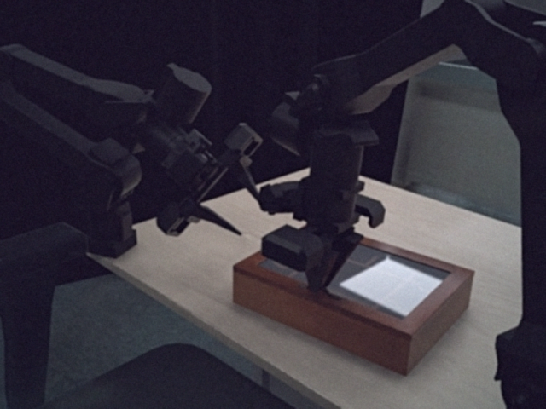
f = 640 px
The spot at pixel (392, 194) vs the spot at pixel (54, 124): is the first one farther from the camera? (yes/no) Yes.
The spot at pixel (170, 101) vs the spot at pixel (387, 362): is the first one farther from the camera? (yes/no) Yes.
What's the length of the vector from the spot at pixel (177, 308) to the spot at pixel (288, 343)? 17.5 centimeters.
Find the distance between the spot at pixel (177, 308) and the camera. 87.6 centimeters.
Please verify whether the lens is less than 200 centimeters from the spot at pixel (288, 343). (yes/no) Yes.
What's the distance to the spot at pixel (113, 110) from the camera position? 88.3 centimeters.
